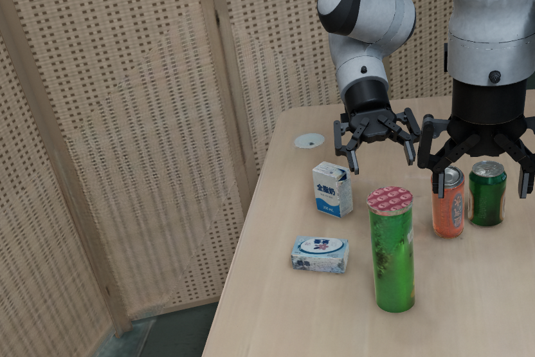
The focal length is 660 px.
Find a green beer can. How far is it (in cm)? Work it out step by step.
Position in the image: (482, 193)
Edge pixels: (485, 227), (488, 160)
Size in the image = √((488 - 485)² + (227 - 160)²) = 67 px
Actual size ≈ 12.5 cm
Depth = focal length · actual size / size in the image = 660 · 12.5 / 67 = 123.1 cm
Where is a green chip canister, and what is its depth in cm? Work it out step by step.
Position in the image: (402, 280)
Edge pixels: (373, 261), (414, 259)
Size in the image = √((414 - 373)² + (261 - 259)²) = 41 px
Actual size ≈ 6.5 cm
Depth = focal length · actual size / size in the image = 660 · 6.5 / 41 = 104.6 cm
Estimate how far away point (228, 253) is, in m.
2.187
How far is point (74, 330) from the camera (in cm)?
205.7
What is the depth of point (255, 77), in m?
1.883
